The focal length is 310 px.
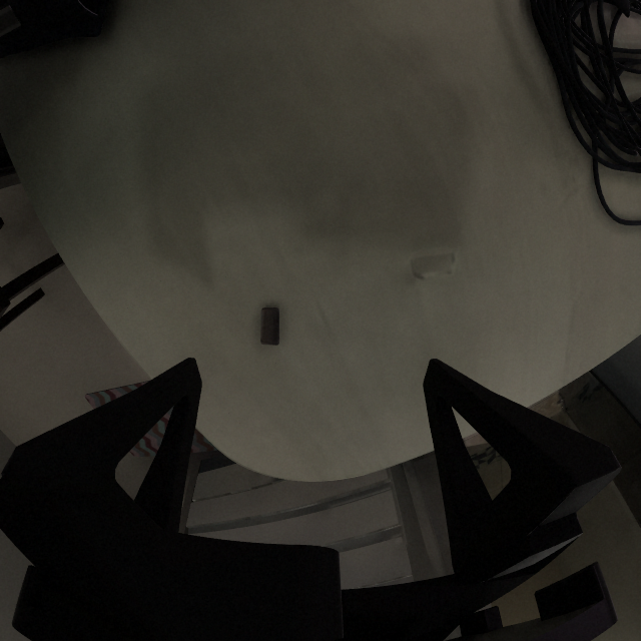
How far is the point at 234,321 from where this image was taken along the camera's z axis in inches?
5.88

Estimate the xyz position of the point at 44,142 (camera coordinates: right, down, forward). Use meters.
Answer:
(-0.138, -0.089, 0.095)

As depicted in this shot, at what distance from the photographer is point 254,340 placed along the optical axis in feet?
0.509

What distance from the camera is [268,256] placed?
5.29 inches

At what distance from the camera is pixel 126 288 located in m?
0.138

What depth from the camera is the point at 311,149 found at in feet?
0.370

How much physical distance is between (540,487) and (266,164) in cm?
13.7

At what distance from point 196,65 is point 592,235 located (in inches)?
8.64

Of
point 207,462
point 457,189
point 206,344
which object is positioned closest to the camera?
point 457,189

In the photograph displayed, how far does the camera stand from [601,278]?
14.4 centimetres

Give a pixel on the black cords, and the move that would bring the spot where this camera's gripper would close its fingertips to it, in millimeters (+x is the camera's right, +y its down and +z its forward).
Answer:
[621, 138], offset (163, -116, -26)

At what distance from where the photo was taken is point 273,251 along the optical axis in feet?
0.438

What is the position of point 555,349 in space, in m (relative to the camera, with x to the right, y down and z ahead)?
(0.157, 0.019, 0.169)

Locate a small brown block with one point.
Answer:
(268, 317)

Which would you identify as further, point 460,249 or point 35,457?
point 460,249

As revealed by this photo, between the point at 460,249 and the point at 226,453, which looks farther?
the point at 226,453

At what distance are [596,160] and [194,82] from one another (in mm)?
198

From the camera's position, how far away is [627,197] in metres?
0.117

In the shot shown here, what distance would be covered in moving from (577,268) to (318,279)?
0.153m
